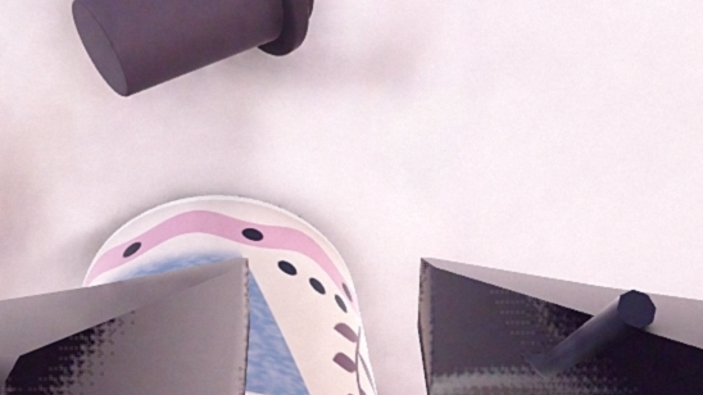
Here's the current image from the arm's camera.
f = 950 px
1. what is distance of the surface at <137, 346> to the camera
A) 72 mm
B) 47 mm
A
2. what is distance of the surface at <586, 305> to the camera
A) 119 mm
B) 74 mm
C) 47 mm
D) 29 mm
B
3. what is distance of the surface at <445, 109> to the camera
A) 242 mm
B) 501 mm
A
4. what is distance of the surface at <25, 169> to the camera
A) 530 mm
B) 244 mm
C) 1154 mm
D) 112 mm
B
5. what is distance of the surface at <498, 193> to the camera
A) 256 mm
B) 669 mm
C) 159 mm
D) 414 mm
A
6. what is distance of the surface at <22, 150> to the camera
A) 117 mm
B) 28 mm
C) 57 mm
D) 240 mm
D
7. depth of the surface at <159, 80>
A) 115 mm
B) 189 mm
B
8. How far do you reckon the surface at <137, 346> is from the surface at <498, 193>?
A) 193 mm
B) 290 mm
A
